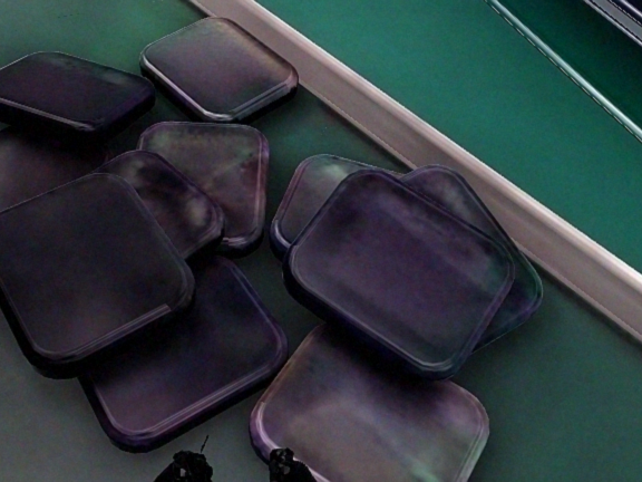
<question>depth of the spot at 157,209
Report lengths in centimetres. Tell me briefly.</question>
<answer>Roughly 16.5 cm.</answer>
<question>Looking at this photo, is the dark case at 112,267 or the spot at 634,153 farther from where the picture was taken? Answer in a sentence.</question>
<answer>The spot at 634,153 is the more distant one.</answer>
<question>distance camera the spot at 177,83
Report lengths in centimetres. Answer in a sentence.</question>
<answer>I'd say 20.7 cm.</answer>
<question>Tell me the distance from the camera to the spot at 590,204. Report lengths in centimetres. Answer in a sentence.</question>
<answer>The camera is 19.6 cm from the spot at 590,204.</answer>
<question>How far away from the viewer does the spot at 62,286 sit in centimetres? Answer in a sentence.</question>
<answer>It's roughly 14.0 cm from the lens.</answer>
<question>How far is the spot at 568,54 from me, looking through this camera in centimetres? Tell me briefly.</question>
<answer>Roughly 23.1 cm.</answer>
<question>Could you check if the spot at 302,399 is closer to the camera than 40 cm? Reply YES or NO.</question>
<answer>YES</answer>
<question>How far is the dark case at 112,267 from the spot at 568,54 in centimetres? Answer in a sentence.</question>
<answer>It comes to 16.8 cm.</answer>
